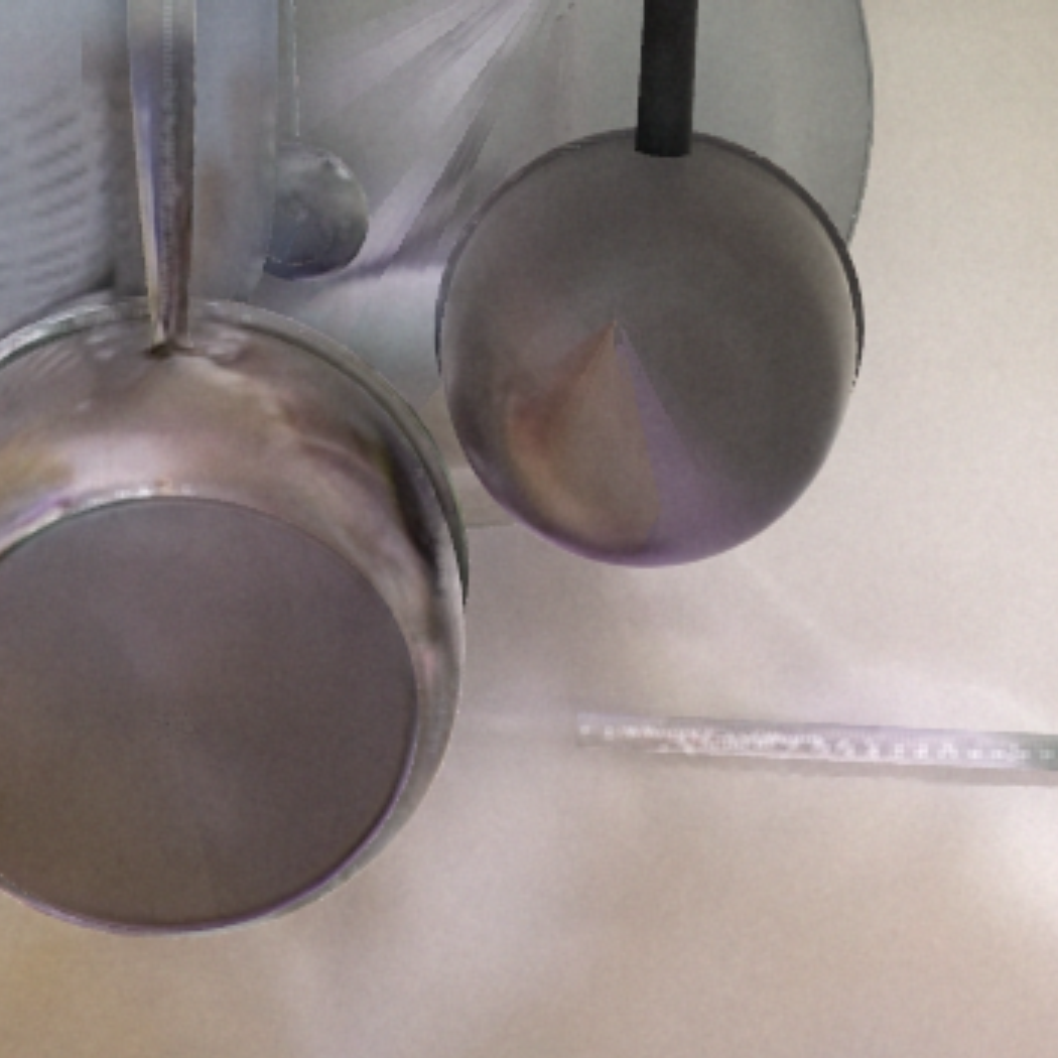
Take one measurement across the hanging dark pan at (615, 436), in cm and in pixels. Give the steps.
Physical size ≈ 11.8 cm
Edges: (508, 513), (785, 172)
Apparent size = sqrt((785 - 508)^2 + (513 - 172)^2) = 439 px
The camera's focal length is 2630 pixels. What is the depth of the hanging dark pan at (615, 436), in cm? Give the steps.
Depth = focal length * physical size / apparent size = 2630 * 11.8 / 439 = 70.7 cm
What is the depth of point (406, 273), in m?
0.788
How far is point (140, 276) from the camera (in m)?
0.696
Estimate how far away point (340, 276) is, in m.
0.792
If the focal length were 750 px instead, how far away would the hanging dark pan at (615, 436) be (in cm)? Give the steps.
Depth = focal length * physical size / apparent size = 750 * 11.8 / 439 = 20.2 cm
